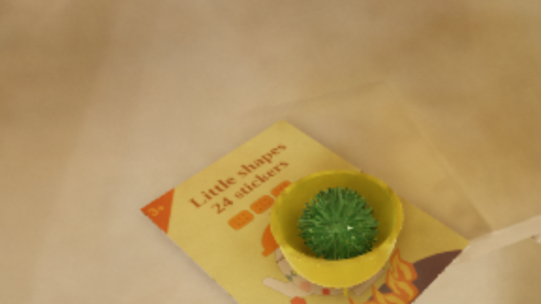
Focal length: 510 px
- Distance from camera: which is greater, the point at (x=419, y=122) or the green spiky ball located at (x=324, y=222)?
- the point at (x=419, y=122)
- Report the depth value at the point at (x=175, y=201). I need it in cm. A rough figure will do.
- 30 cm
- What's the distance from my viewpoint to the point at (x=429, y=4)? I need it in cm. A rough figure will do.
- 43 cm
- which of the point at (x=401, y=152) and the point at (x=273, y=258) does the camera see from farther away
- the point at (x=401, y=152)
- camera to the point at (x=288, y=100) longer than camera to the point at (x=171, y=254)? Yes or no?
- yes
